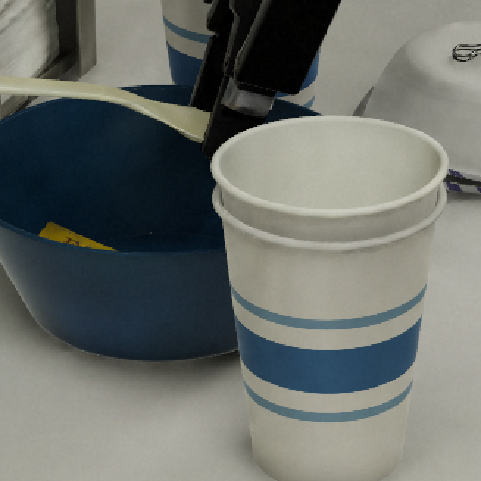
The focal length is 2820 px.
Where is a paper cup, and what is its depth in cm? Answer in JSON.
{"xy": [374, 178], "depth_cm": 110.7}
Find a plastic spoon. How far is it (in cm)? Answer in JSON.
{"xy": [183, 122], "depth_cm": 120.7}
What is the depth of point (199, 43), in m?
1.31
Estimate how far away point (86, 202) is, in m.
1.28
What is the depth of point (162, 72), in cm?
147.6
